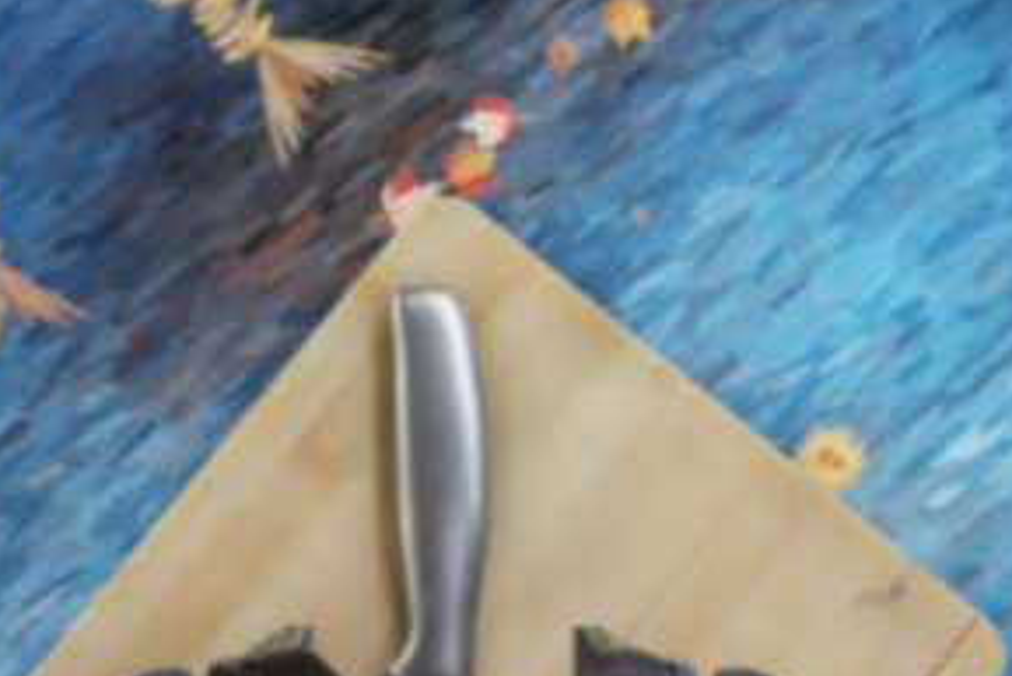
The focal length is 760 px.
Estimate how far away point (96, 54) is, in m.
0.267
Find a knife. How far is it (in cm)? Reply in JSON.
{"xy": [446, 425], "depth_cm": 22.6}
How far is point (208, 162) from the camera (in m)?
0.265
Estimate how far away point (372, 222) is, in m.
0.263
